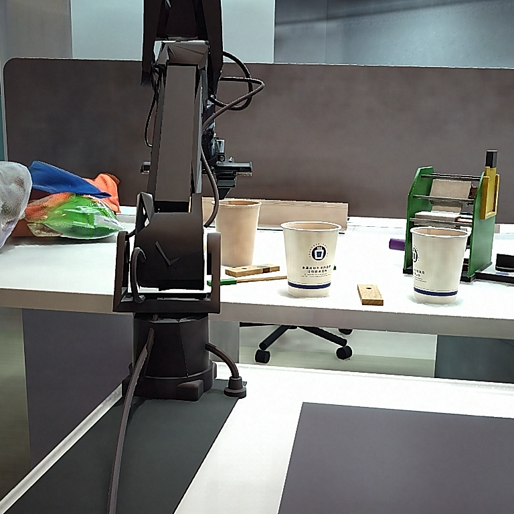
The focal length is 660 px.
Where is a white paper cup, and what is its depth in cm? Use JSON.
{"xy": [300, 246], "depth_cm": 80.5}
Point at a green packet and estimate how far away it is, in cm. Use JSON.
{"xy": [71, 219], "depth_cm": 112.1}
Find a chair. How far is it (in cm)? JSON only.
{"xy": [262, 354], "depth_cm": 271.7}
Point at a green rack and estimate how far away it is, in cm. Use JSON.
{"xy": [440, 209], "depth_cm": 100.4}
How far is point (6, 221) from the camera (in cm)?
102.4
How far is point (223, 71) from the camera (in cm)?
142.1
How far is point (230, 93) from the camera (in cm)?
142.8
